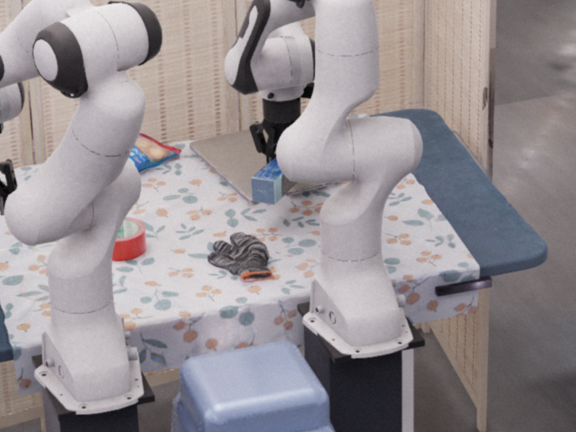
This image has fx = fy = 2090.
In terms of distance from the camera, does the spot at (165, 124) exceed the spot at (439, 300)?
yes
Which lies at the greater depth: the spot at (97, 56) or the spot at (454, 215)?
spot at (454, 215)
the camera and the spot at (132, 186) more than 20 ft apart?
no
